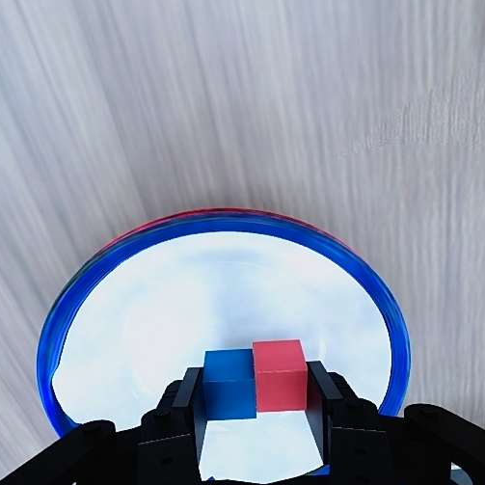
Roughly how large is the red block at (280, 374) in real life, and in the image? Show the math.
Actual span ≈ 2.8 cm
Opposite edges: (279, 340), (282, 411)
Span in the image = √((282 − 279)² + (411 − 340)²) = 71 px
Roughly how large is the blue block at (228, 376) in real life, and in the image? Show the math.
Actual span ≈ 2.8 cm
Opposite edges: (227, 350), (230, 420)
Span in the image = √((230 − 227)² + (420 − 350)²) = 70 px
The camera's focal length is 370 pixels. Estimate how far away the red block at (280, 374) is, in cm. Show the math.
Distance from the camera = focal length × actual span ÷ span in the image = 370 × 2.8 ÷ 71 = 14.6 cm
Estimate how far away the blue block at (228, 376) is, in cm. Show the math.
Distance from the camera = focal length × actual span ÷ span in the image = 370 × 2.8 ÷ 70 = 14.8 cm
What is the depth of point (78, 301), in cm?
13.0
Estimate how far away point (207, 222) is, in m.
0.115
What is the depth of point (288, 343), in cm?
15.4
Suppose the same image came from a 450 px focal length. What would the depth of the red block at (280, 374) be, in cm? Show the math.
Distance from the camera = focal length × actual span ÷ span in the image = 450 × 2.8 ÷ 71 = 17.7 cm
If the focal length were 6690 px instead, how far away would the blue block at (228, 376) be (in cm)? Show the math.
Distance from the camera = focal length × actual span ÷ span in the image = 6690 × 2.8 ÷ 70 = 267.6 cm
